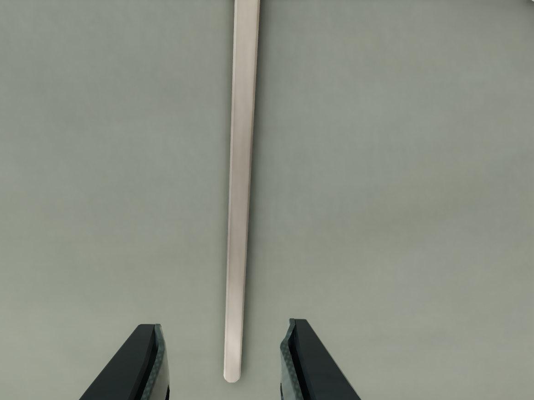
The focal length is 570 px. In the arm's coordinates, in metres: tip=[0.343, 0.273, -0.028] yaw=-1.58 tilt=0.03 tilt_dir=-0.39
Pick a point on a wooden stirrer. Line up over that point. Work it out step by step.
Wooden stirrer: pixel (244, 106)
Where the gripper would land: (230, 200)
Error right in the image ≈ 0.004 m
Error up in the image ≈ 0.029 m
Image right, in the arm's axes = (cos(yaw), sin(yaw)) = (cos(-1.58), sin(-1.58)) = (-0.009, -1.000)
Image up, in the arm's axes = (-sin(yaw), cos(yaw)) = (1.000, -0.009)
Move = error right × image right + error up × image up = 0.004 × (-0.009, -1.000) + 0.029 × (1.000, -0.009) = (0.029, -0.004) m
New position = tip + move = (0.343, 0.273) + (0.029, -0.004) = (0.372, 0.269) m
Length of the move = √(0.029² + (-0.004)²) = 0.029 m
Lined up before the move (within 0.02 m)? 0.029 ≥ 0.02, so no
